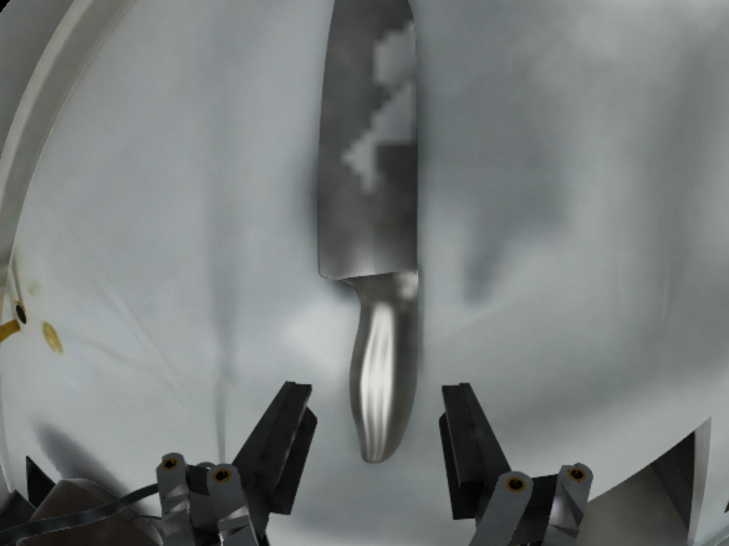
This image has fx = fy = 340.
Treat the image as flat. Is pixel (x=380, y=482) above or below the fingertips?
below
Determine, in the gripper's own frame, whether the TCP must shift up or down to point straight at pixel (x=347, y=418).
down
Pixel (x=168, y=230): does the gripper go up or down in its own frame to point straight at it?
up
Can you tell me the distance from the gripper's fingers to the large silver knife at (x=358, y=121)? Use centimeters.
~12.7cm
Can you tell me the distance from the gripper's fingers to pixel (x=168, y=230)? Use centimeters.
~15.3cm
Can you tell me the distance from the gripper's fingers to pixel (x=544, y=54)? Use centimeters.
~18.8cm
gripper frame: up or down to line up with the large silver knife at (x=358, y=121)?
up
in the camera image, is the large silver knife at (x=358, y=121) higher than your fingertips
yes
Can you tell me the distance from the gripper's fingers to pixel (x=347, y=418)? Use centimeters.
~8.5cm
